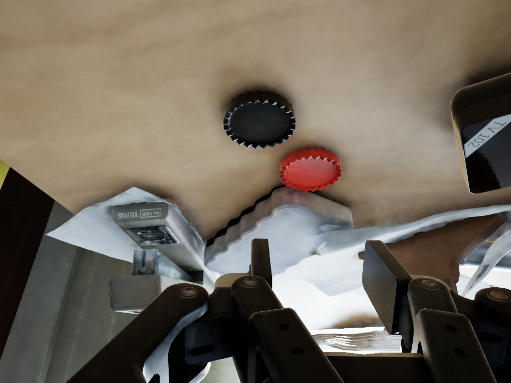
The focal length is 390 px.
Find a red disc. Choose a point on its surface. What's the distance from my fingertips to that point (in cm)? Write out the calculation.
Where the fingertips would meet: at (314, 258), depth ≈ 17.1 cm
Red disc: at (293, 172), depth ≈ 20.8 cm
Forward = object depth − fingertip depth = 20.8 − 17.1 = 3.7 cm
Right of the fingertips ≈ -0.6 cm
Down from the fingertips ≈ -3.9 cm
Straight-line distance = √(forward² + right² + down²) = √(3.7² + (-0.6)² + (-3.9)²) = 5.4 cm
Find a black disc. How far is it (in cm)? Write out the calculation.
Pixel: (258, 126)
Edges: (223, 121), (295, 117)
Span in the image = √((295 − 223)² + (121 − 117)²) = 72 px
True span ≈ 3.2 cm
Distance from the camera = focal length × true span ÷ span in the image = 390 × 3.2 ÷ 72 = 17.3 cm
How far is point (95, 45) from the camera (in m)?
0.15
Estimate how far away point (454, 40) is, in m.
0.14
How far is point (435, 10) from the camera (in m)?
0.13
